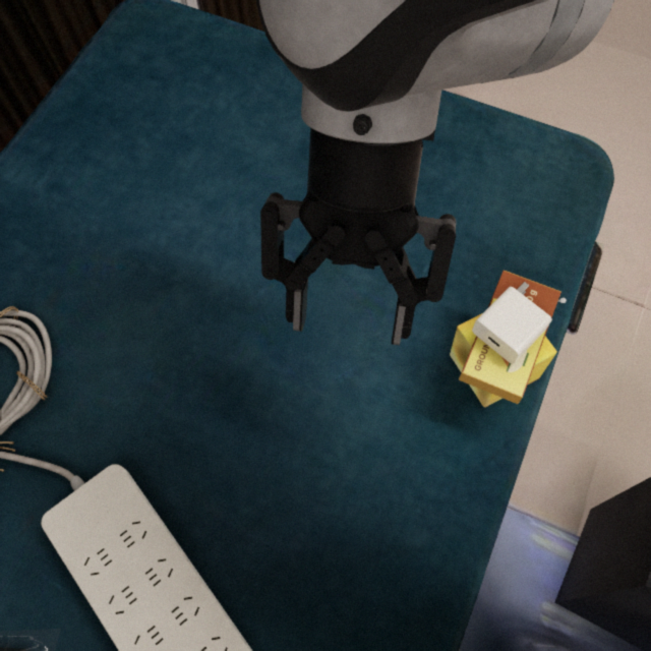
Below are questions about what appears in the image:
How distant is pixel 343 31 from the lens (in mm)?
272

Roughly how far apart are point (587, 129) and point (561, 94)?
0.399ft

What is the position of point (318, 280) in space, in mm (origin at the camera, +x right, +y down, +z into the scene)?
(-8, -51, 800)

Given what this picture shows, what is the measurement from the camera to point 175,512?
696 millimetres

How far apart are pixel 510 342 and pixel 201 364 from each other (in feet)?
1.071

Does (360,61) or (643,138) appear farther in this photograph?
(643,138)

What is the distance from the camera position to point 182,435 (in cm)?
72.8

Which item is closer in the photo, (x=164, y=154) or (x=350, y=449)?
(x=350, y=449)

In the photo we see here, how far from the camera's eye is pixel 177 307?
2.588ft

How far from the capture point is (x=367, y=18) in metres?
0.264

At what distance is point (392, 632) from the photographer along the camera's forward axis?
25.50 inches

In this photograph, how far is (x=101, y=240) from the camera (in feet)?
2.713

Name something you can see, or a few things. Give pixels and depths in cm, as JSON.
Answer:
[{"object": "coiled power cord", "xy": [35, 363], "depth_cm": 74.0}, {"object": "white adapter", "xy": [497, 331], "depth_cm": 64.1}, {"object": "white power strip", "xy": [136, 601], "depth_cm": 63.5}]

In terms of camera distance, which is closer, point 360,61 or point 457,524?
point 360,61

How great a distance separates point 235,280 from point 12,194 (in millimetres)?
303

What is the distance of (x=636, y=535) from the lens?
754 millimetres

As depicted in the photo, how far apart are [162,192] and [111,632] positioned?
49.0 cm

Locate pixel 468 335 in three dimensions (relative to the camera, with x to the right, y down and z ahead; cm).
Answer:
(14.0, 0.9, 69.0)
